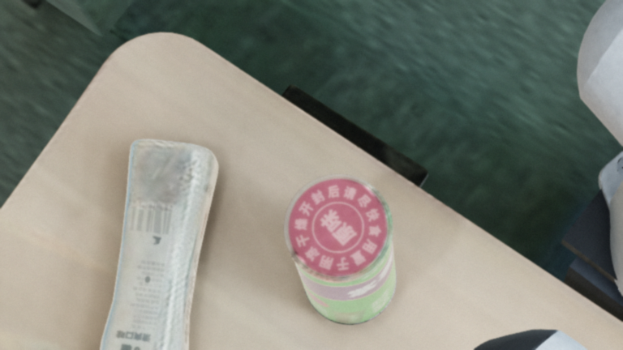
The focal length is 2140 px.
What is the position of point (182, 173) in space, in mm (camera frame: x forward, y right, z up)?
(1513, -91, 1)

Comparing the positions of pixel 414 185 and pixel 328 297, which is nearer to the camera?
pixel 328 297

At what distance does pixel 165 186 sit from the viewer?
1513 millimetres

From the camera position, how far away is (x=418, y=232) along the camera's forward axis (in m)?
1.556

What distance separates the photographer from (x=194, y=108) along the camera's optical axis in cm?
158.5

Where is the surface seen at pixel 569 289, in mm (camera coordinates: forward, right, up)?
(1542, 186, -83)

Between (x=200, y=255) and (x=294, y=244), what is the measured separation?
8.63 inches

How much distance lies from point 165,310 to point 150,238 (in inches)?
2.07

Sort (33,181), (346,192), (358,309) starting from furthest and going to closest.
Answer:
(33,181)
(358,309)
(346,192)

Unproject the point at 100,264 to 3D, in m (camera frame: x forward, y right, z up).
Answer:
(1.565, -0.155, -0.066)

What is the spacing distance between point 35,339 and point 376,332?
24.8 centimetres

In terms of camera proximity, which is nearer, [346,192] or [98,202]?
[346,192]

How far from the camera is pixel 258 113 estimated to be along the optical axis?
1.582 m

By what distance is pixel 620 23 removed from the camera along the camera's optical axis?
3.882ft

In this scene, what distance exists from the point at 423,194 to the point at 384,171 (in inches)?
1.29

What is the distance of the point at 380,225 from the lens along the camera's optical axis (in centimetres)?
135.4

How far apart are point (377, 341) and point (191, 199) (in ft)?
0.559

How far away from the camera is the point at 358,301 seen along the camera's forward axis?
1448mm

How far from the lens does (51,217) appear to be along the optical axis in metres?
1.574

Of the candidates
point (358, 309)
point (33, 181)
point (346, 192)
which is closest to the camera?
point (346, 192)

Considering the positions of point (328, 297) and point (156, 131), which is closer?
point (328, 297)

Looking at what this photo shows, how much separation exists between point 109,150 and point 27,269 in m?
0.106

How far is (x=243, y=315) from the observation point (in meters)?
1.551
